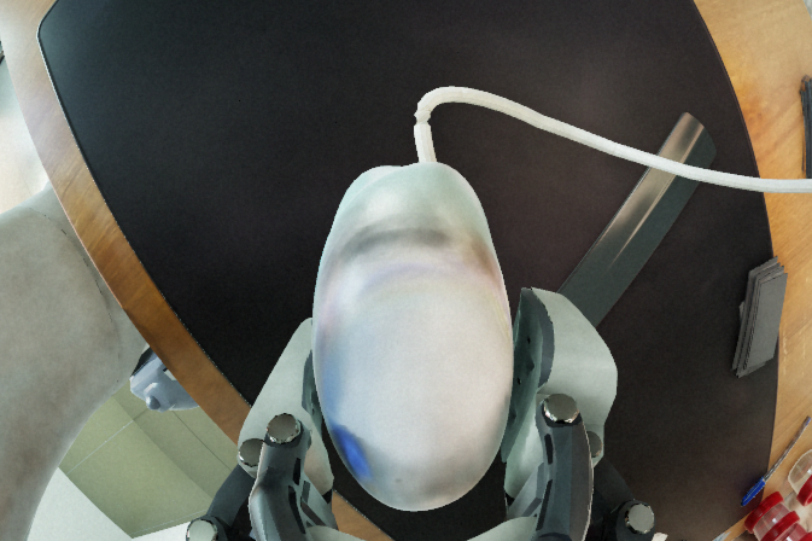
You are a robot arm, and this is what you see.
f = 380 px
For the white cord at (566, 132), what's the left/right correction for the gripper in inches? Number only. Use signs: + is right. +2.5
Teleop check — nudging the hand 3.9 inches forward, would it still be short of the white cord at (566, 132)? No.
